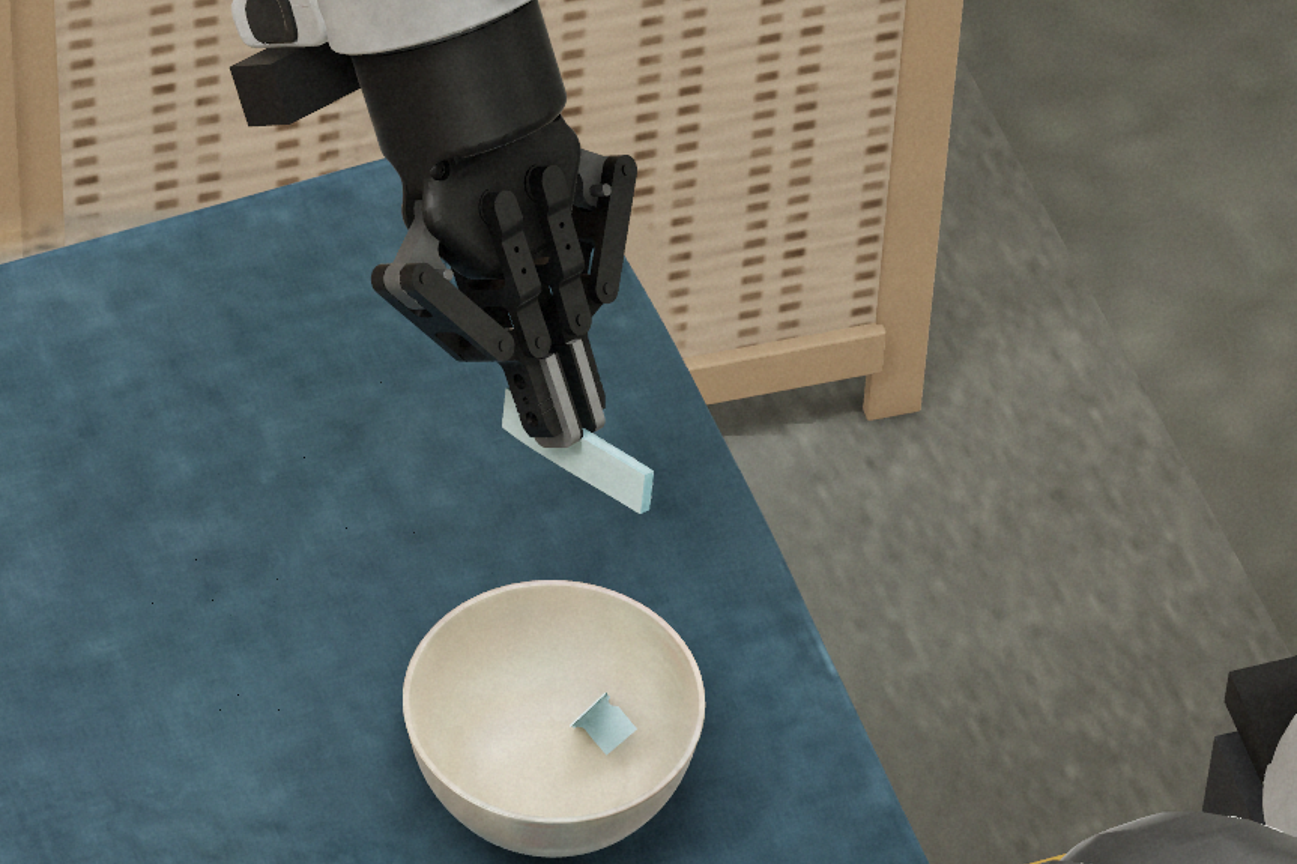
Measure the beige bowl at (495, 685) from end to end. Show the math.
Physical span ≈ 12.0 cm
Endpoints: (416, 648), (680, 780)
Apparent span = √((680 − 416)² + (780 − 648)²) = 295 px
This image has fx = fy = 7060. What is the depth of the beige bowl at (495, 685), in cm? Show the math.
Distance from the camera = focal length × physical span ÷ apparent span = 7060 × 12.0 ÷ 295 = 287.2 cm
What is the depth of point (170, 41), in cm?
345.8
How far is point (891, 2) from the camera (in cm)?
356.5
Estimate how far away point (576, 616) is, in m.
2.786
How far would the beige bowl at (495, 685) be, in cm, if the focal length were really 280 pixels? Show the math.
Distance from the camera = focal length × physical span ÷ apparent span = 280 × 12.0 ÷ 295 = 11.4 cm
